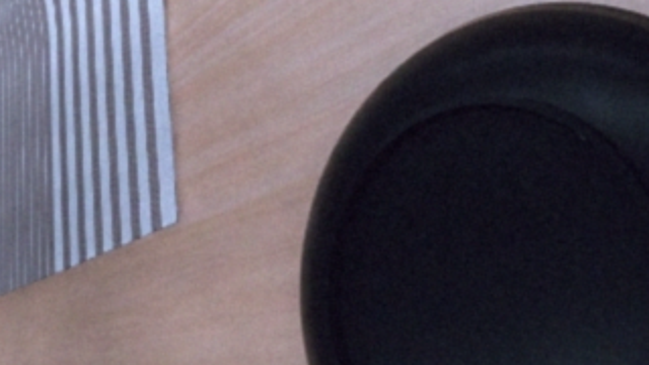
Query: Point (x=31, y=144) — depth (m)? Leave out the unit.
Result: 0.520
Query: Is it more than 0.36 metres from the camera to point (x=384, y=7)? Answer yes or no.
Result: No.
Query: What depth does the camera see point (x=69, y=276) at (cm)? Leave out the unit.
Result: 45.8
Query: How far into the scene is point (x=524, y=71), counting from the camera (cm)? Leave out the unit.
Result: 19.2
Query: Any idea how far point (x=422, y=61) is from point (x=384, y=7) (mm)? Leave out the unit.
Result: 53
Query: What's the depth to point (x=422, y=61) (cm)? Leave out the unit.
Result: 22.9
